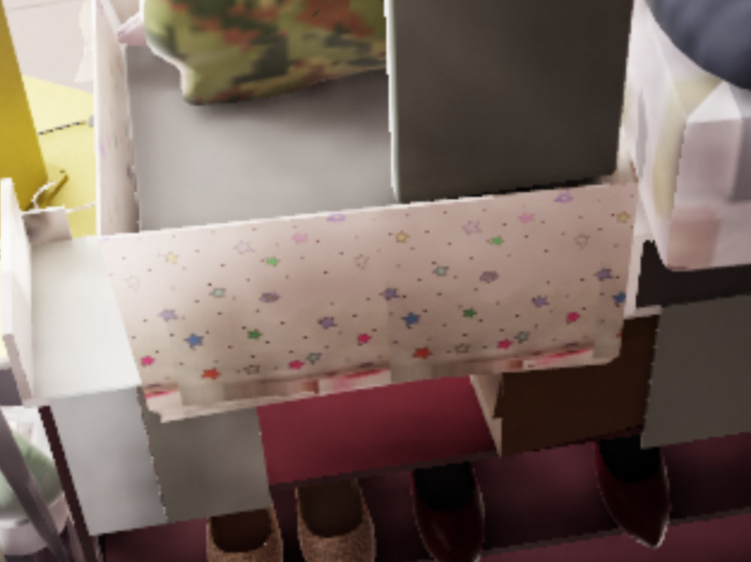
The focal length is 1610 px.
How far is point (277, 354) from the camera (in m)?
1.216
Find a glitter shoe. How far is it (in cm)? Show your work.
Pixel: (334, 551)
Edges: (302, 549), (373, 538)
Size in pixels = √((373 − 302)² + (549 − 538)²) = 72 px
Actual size ≈ 6.9 cm
Depth = focal length × actual size / size in pixels = 1610 × 6.9 / 72 = 154.3 cm
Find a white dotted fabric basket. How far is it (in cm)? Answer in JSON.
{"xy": [373, 265], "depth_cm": 116.1}
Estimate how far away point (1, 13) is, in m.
2.007
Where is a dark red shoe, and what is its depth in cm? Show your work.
Pixel: (461, 519)
Edges: (418, 528), (484, 517)
Size in pixels = √((484 − 418)² + (528 − 517)²) = 67 px
Actual size ≈ 6.5 cm
Depth = focal length × actual size / size in pixels = 1610 × 6.5 / 67 = 156.2 cm
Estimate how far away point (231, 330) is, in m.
1.187
